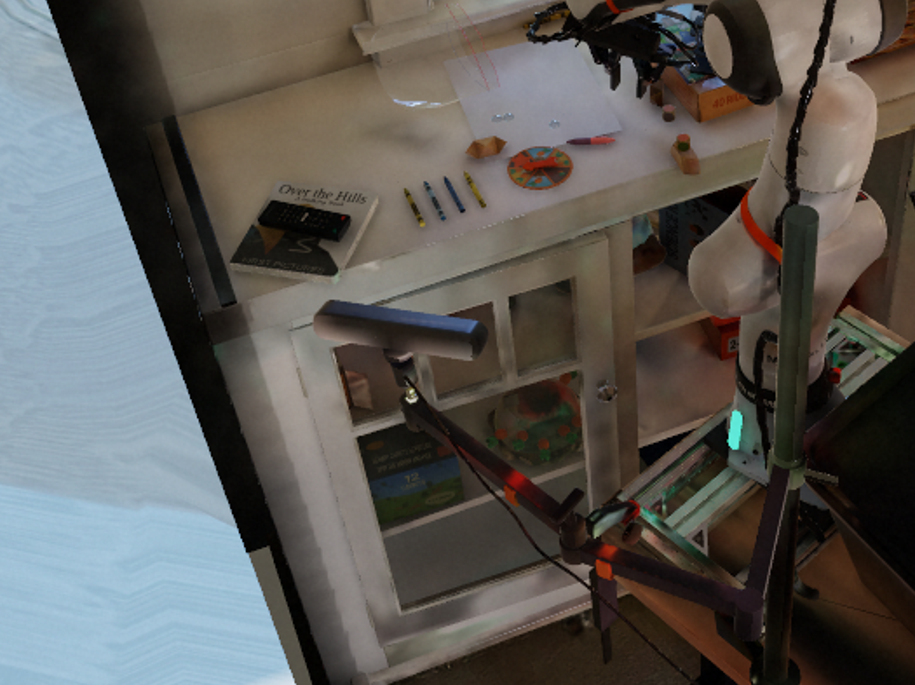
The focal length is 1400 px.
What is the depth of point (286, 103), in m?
2.25
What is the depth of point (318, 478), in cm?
227.5
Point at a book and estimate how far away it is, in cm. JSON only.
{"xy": [297, 253], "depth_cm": 196.6}
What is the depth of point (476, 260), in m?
2.04
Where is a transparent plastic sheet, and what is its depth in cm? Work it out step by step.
Location: (412, 70)
Edge pixels: (378, 75), (482, 39)
Apparent span = √((482 - 378)² + (75 - 39)²) = 110 px
True span ≈ 17.5 cm
Depth = focal length · true span / apparent span = 1400 · 17.5 / 110 = 222.7 cm
